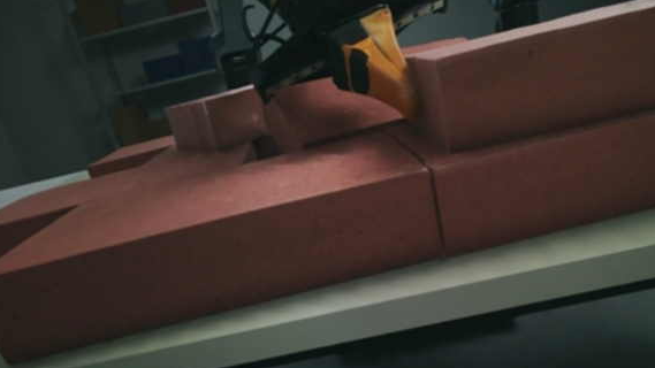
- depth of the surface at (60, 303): 21.2 centimetres
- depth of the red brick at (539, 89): 21.0 centimetres
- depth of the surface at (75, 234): 24.2 centimetres
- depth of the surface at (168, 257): 21.0 centimetres
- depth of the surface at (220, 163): 34.7 centimetres
